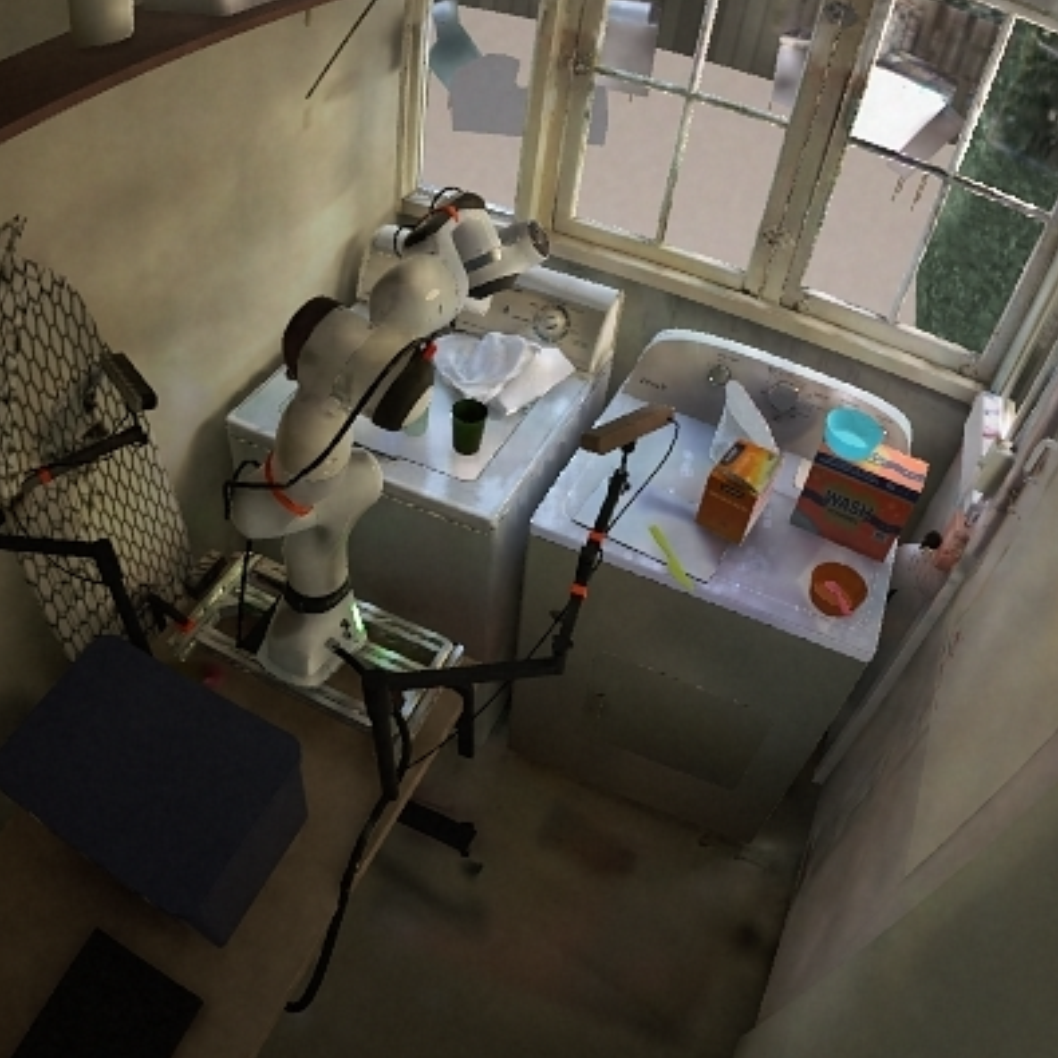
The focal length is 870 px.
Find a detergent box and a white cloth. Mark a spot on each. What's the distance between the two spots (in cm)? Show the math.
Detergent box: at (858, 491), depth ~ 173.3 cm
White cloth: at (515, 373), depth ~ 193.6 cm
Gap in the image plane ~ 77.9 cm
Depth gap = 193.6 - 173.3 = 20.3 cm
Total distance = sqrt(gap in the image plane**2 + depth gap**2) = sqrt(77.9**2 + 20.3**2) = 80.5 cm
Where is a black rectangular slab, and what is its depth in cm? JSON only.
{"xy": [116, 1008], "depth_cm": 102.3}
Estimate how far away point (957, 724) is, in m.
1.48
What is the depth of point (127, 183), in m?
1.26
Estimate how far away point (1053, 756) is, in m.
1.02
